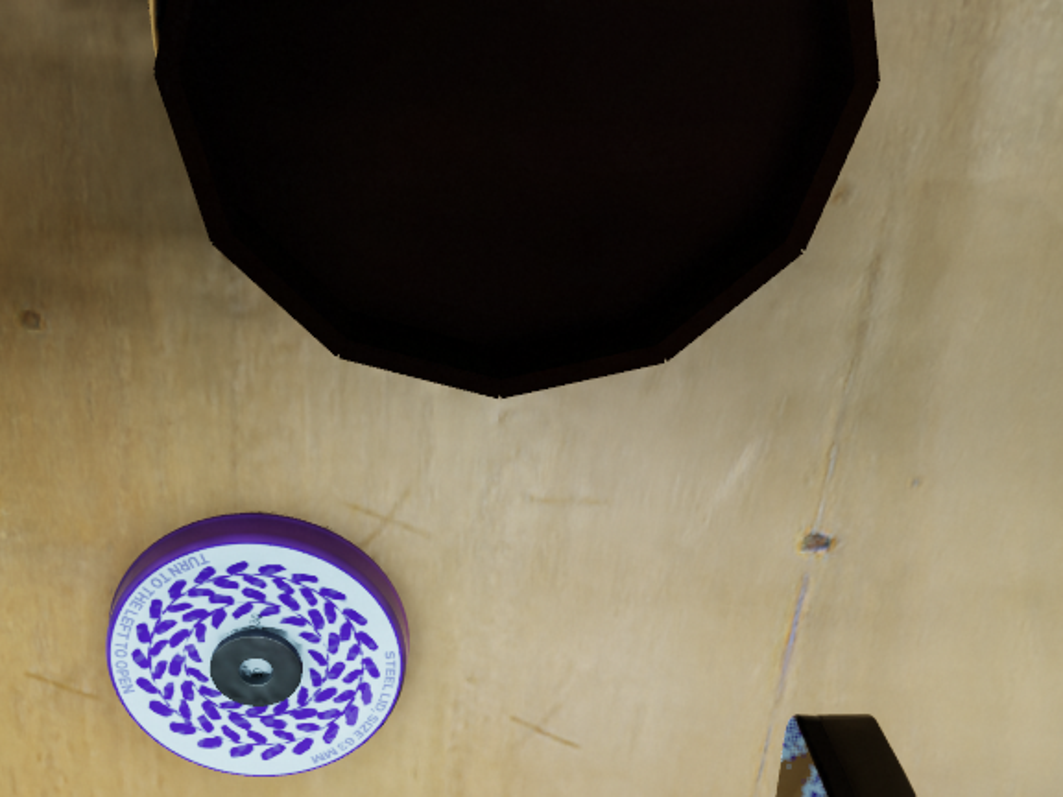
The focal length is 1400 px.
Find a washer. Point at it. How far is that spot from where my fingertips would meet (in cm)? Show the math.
Where the fingertips would meet: pixel (340, 722), depth ≈ 13.0 cm
Washer: pixel (226, 683), depth ≈ 30.2 cm
Ahead = object depth − fingertip depth = 30.2 − 13.0 = 17.2 cm
Right of the fingertips ≈ -3.2 cm
Down from the fingertips ≈ 3.2 cm
Straight-line distance = √(ahead² + right² + down²) = √(17.2² + (-3.2)² + 3.2²) = 17.8 cm
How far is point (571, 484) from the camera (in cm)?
29.2
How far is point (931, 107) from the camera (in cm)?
25.5
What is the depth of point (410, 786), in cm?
33.1
